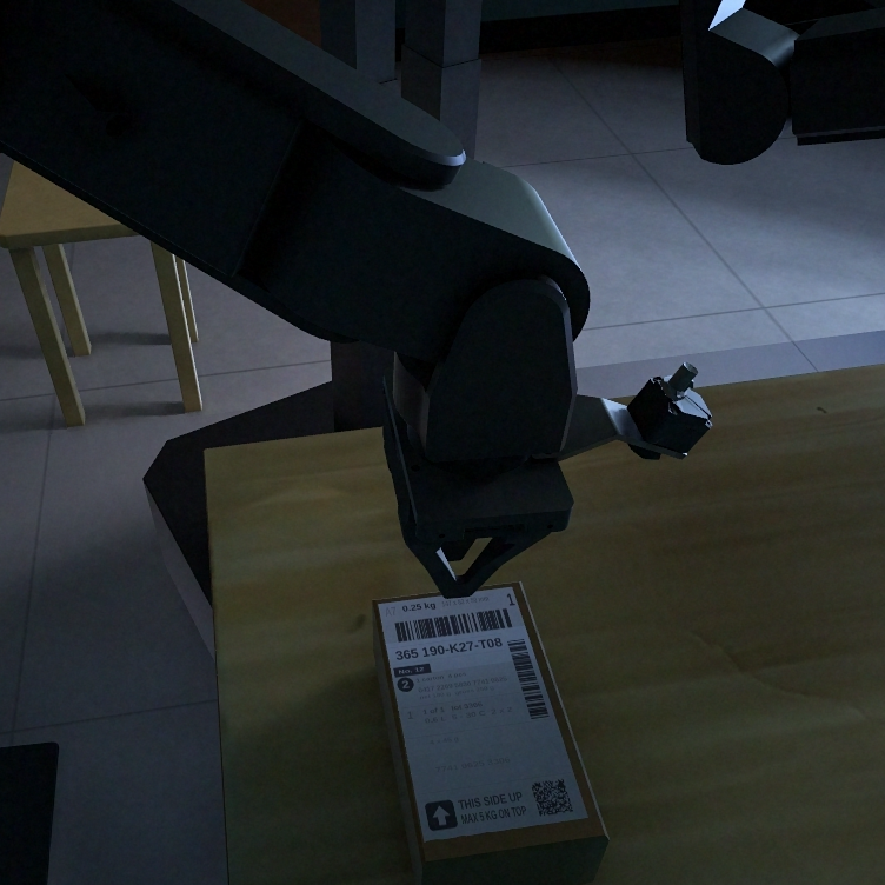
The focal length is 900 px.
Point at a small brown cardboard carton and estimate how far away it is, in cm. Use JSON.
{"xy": [561, 850], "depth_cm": 40.6}
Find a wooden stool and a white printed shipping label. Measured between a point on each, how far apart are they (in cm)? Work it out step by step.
Wooden stool: pixel (55, 207), depth ≈ 158.9 cm
White printed shipping label: pixel (494, 680), depth ≈ 46.3 cm
Offset in the image plane ≈ 80.6 cm
Depth offset = 158.9 - 46.3 = 112.6 cm
Distance = √(offset in the image plane² + depth offset²) = √(80.6² + 112.6²) = 138.5 cm
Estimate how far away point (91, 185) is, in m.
0.31
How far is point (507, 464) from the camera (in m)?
0.38
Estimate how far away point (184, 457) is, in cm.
140.3
